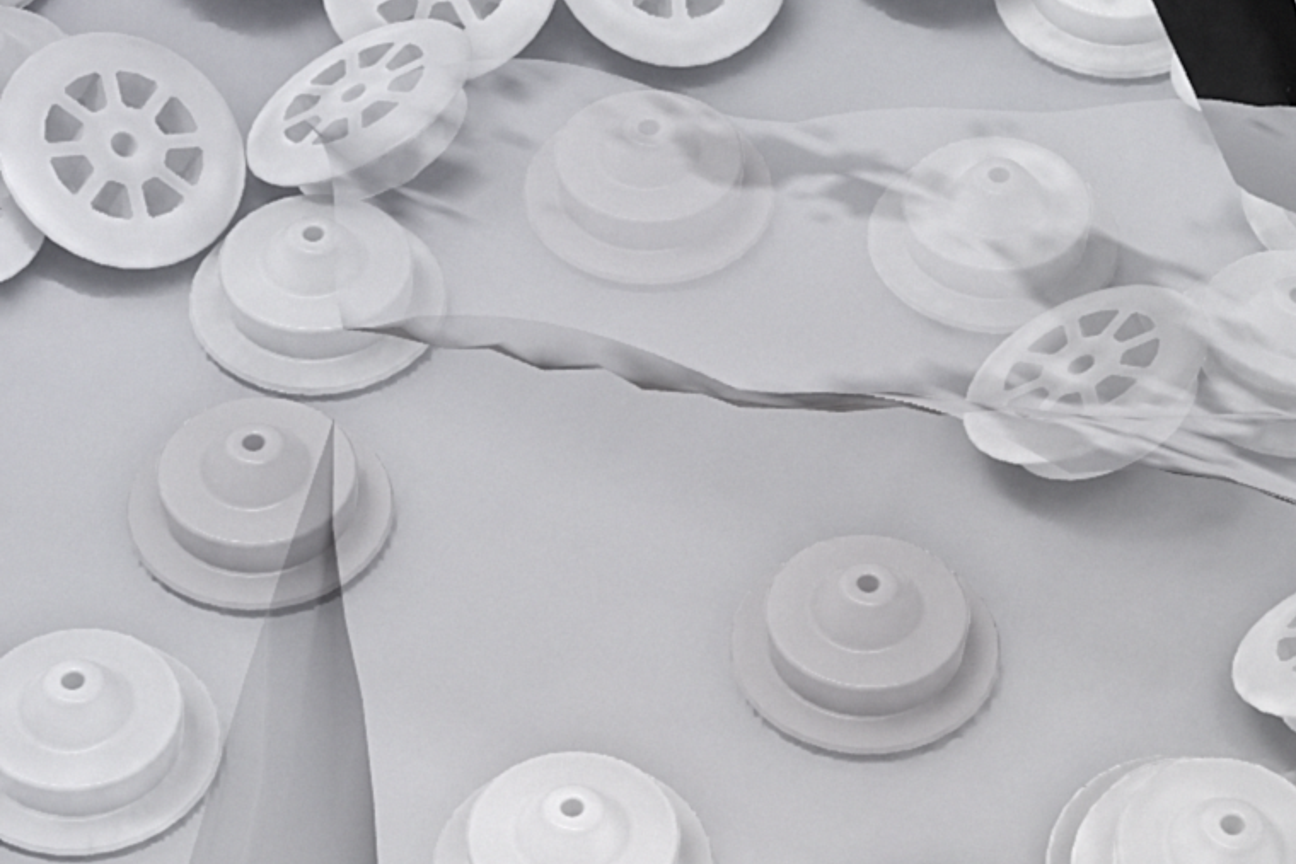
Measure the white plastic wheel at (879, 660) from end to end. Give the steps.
Real size ≈ 2.6 cm
Opposite edges: (769, 572), (959, 724)
Size in pixels = √((959 - 769)² + (724 - 572)²) = 243 px
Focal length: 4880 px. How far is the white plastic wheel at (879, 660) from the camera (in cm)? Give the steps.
Depth = focal length · real size / size in pixels = 4880 · 2.6 / 243 = 52.2 cm
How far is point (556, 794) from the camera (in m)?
0.483
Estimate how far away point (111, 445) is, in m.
0.526
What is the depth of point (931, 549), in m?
0.521
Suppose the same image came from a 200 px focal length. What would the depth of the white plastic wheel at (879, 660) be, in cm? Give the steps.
Depth = focal length · real size / size in pixels = 200 · 2.6 / 243 = 2.1 cm
